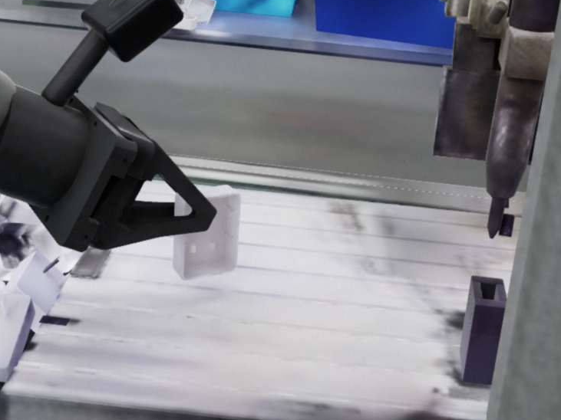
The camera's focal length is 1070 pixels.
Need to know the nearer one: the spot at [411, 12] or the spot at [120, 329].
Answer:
The spot at [120, 329].
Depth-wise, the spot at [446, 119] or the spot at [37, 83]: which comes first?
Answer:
The spot at [446, 119].
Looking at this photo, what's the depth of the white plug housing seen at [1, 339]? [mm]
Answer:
627 millimeters.
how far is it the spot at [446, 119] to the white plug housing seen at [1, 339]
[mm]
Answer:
286 millimeters.
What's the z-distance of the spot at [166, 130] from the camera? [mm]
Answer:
1062 millimeters.
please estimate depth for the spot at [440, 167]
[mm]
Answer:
1025 millimeters.
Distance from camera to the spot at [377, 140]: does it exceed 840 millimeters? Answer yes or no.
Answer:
Yes.
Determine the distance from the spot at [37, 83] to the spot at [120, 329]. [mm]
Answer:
609 millimeters.
